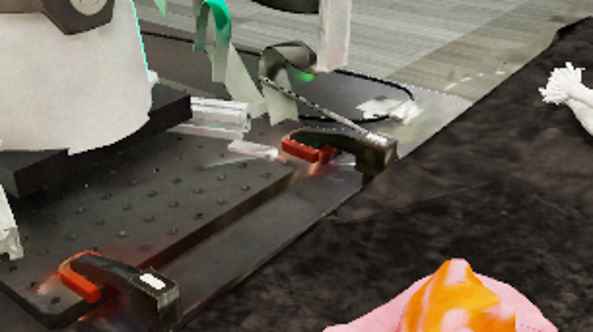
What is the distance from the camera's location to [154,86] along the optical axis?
594mm

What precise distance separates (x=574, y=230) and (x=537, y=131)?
124 mm

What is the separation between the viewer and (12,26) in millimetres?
462

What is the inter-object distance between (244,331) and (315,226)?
0.092m

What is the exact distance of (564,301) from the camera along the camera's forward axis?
366 mm

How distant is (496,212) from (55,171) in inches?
11.81

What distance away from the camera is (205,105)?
61.8cm

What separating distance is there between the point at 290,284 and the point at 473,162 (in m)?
0.178

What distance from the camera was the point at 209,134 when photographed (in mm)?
608

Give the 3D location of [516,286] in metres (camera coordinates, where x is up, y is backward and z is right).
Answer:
(-0.062, -0.376, 0.110)

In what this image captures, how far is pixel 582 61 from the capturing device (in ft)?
2.107

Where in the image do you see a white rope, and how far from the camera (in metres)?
[566,88], 0.522 metres

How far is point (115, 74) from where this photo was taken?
20.04 inches

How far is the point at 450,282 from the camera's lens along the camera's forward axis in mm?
254

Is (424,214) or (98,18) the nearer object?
(424,214)

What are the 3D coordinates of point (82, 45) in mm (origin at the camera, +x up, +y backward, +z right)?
(86, -483, -153)
